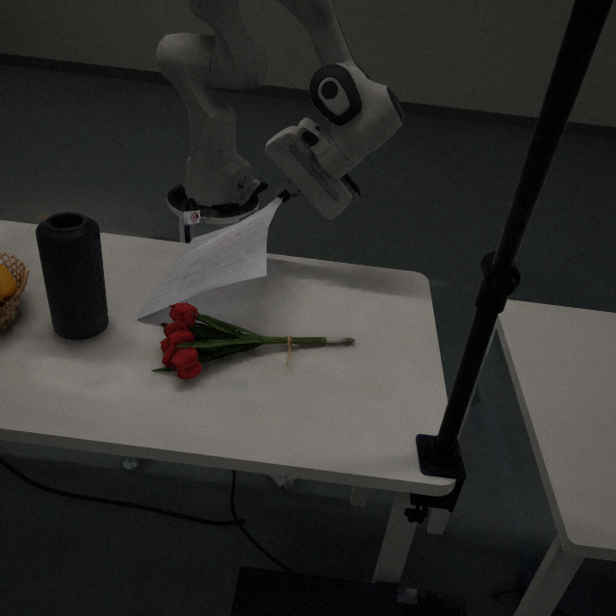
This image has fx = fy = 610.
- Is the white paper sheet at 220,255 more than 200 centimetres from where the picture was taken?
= Nope.
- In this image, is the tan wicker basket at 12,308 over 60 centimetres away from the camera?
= Yep.
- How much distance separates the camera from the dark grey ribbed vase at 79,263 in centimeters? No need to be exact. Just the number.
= 97
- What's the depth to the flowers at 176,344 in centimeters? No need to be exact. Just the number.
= 98
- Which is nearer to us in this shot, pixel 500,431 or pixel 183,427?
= pixel 183,427
